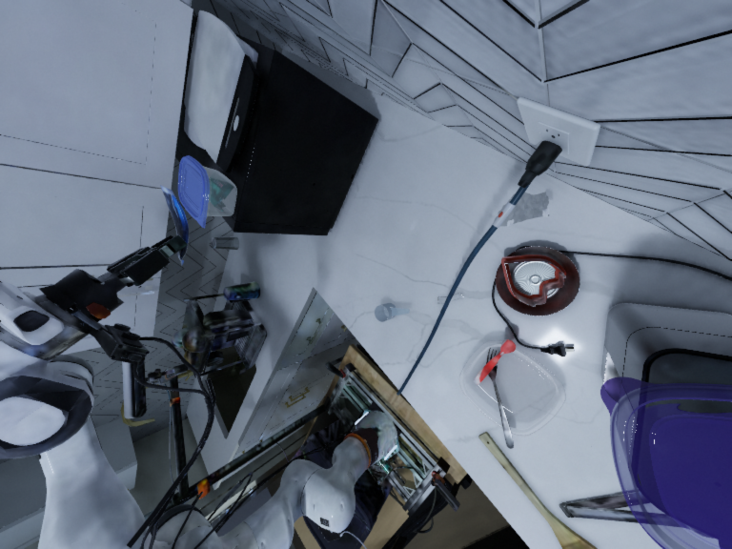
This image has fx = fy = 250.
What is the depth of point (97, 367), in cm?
128.8
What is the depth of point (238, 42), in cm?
46.9
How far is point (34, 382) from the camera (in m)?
0.310
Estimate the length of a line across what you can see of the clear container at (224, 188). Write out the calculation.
Real size ≈ 10.6 cm
Edges: (219, 171), (223, 216)
Size in pixels = sqrt((223 - 219)^2 + (216 - 171)^2) = 45 px
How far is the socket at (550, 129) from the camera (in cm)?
25.0
